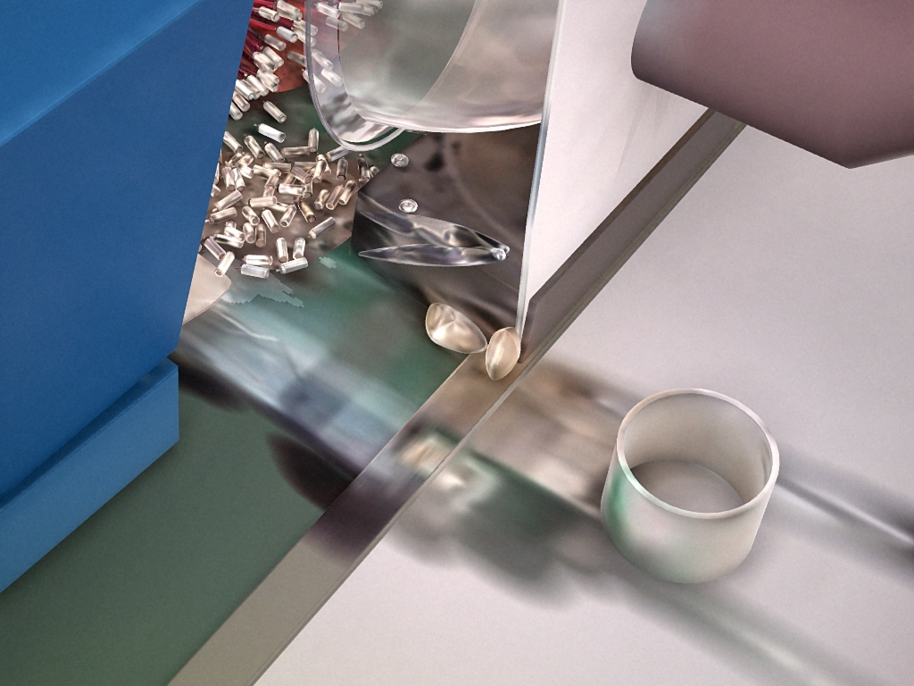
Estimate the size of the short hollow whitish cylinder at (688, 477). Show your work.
Real span ~ 8.8 cm
Opposite edges: (653, 576), (719, 393)
Span in the image = sqrt((719 - 653)**2 + (576 - 393)**2) = 195 px
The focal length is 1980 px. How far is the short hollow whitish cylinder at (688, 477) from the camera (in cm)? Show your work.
Distance = focal length * real span / span in the image = 1980 * 8.8 / 195 = 89.4 cm
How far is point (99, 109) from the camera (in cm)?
64.2
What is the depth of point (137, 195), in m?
0.71
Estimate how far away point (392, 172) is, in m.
0.97
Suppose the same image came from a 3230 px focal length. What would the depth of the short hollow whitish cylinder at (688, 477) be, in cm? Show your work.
Distance = focal length * real span / span in the image = 3230 * 8.8 / 195 = 145.8 cm
